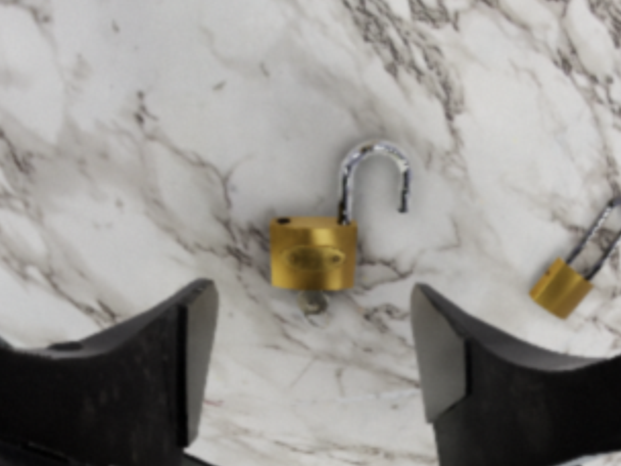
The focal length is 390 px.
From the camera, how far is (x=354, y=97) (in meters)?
0.15

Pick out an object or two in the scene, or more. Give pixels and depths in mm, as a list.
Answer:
- brass padlock (325, 248): 165 mm

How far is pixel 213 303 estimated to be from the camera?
14.5 centimetres

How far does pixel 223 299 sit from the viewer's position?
19.6 centimetres

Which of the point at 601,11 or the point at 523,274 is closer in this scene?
the point at 601,11

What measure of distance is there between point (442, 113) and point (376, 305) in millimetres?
98

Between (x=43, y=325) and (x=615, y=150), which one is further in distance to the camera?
(x=43, y=325)

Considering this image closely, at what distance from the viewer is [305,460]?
0.26 metres

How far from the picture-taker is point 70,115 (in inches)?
6.16

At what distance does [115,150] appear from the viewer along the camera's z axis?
0.16m

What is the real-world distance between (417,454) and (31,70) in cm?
34.1

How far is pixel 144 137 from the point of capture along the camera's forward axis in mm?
161

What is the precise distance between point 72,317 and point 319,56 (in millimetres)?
204

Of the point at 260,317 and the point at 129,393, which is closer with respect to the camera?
the point at 129,393

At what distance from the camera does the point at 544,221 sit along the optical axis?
0.17 metres

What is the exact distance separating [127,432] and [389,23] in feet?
0.52

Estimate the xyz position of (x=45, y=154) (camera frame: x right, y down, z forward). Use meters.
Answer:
(-0.133, -0.040, 0.165)

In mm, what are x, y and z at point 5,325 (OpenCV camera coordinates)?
(-221, 65, 220)
